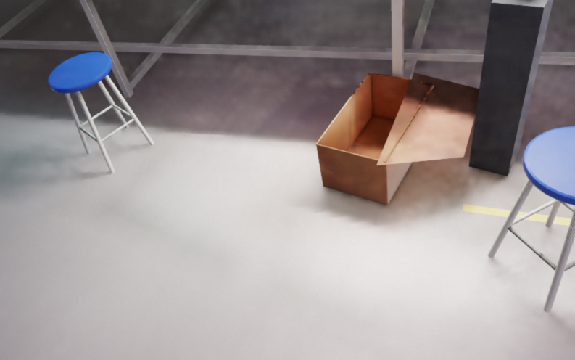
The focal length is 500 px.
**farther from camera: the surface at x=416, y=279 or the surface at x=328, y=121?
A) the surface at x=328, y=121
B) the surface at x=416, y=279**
A) the surface at x=328, y=121

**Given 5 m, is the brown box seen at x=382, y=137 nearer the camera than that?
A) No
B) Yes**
B) Yes

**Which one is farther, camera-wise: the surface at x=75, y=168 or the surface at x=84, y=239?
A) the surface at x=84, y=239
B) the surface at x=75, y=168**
B) the surface at x=75, y=168

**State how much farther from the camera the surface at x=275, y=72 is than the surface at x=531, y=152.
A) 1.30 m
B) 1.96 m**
A) 1.30 m

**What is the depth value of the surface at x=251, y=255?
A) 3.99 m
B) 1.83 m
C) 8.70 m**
B) 1.83 m

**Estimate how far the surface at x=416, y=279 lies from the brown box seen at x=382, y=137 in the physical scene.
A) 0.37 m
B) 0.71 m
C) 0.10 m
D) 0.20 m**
B) 0.71 m

